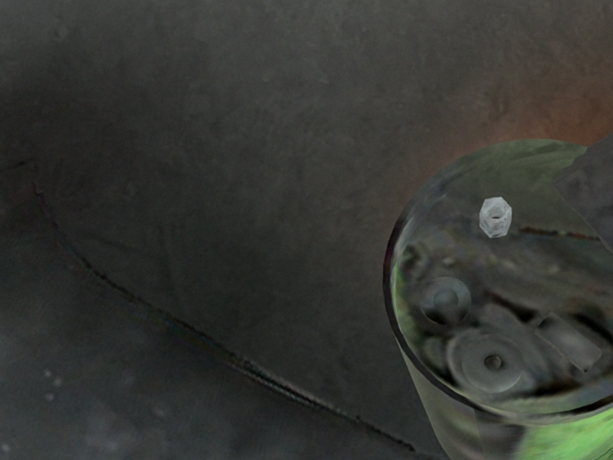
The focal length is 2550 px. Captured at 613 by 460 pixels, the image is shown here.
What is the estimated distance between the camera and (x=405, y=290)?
2199mm

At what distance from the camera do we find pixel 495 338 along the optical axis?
2.168m

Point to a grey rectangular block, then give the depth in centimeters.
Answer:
(567, 344), 215.6 centimeters

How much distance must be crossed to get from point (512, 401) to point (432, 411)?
0.389 ft

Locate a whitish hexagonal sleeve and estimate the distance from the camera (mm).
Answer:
[495, 204], 2197 mm

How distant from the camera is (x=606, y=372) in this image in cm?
215.7

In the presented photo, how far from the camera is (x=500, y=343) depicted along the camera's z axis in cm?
216.6

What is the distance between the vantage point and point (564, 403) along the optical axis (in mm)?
2148

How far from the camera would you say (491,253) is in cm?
220.7

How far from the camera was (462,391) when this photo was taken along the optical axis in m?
2.159

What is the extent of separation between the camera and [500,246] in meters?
2.210

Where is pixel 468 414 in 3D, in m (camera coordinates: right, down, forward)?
(0.136, 0.155, 2.143)

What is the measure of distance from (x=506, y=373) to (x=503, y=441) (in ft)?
0.228

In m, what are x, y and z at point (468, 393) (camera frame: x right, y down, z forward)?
(0.137, 0.138, 2.158)

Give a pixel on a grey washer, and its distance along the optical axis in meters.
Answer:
[482,376], 2.156 meters

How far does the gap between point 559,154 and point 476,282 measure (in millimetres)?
134

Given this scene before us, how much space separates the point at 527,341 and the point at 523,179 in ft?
0.499
